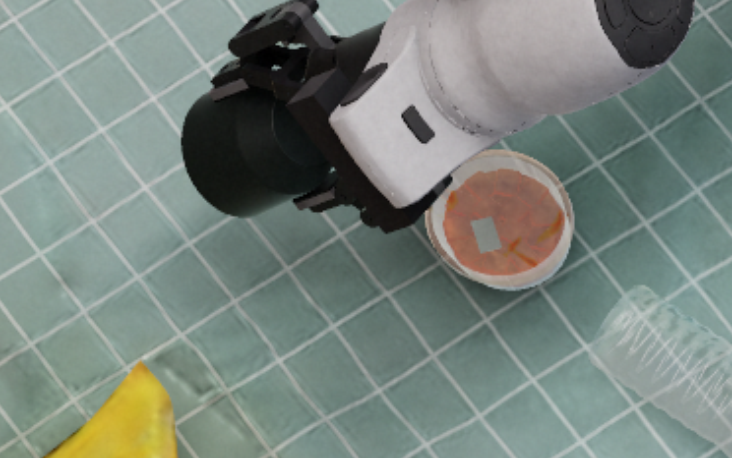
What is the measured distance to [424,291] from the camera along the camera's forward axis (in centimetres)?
273.6

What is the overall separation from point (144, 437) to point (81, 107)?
248 millimetres

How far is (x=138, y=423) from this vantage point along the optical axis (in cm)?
264.3

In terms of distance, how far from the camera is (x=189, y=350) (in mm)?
2716

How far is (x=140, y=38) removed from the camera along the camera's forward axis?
2807 mm

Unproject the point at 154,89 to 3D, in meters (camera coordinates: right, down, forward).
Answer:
(-0.129, -0.085, 2.792)

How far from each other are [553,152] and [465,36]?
1.248ft

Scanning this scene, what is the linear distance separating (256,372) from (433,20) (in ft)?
1.172

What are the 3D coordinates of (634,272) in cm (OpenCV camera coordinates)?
(16.0, 2.6, 274.5)

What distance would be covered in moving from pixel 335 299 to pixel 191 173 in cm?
16.5

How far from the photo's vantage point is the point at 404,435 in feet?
8.841

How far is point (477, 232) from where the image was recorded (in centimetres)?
269.3

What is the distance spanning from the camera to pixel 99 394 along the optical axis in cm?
270.2

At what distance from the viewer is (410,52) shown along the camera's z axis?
7.974ft

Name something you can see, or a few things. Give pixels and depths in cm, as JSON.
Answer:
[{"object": "clear water bottle", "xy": [670, 376], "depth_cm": 265.9}]
